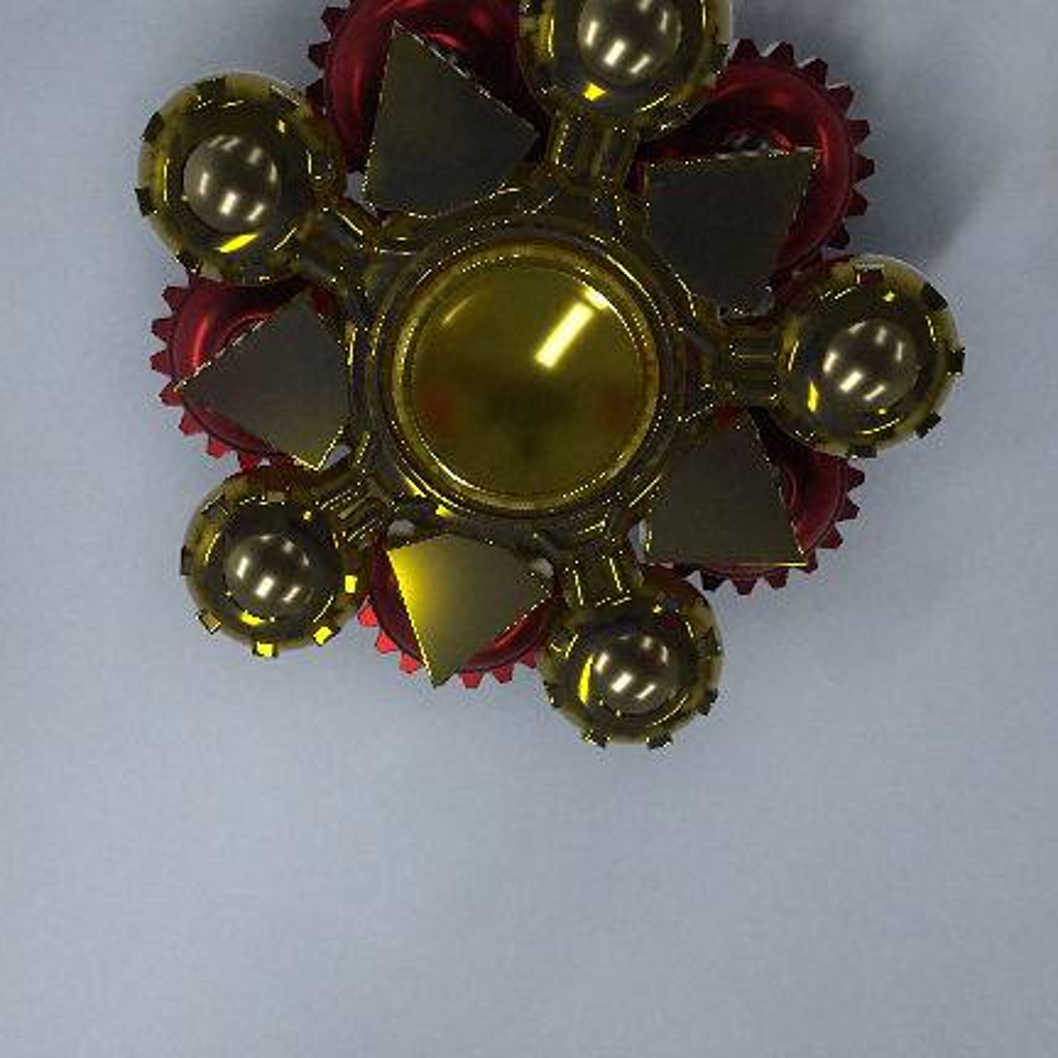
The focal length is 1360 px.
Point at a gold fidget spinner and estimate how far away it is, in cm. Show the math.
Position in the image: (569, 375)
Opposite edges: (519, 7), (605, 746)
Apparent size = sqrt((605 - 519)**2 + (746 - 7)**2) = 744 px
Physical size ~ 6.7 cm
Depth = focal length * physical size / apparent size = 1360 * 6.7 / 744 = 12.2 cm
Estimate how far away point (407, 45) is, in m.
0.112
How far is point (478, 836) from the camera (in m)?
0.163
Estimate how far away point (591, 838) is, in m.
0.162
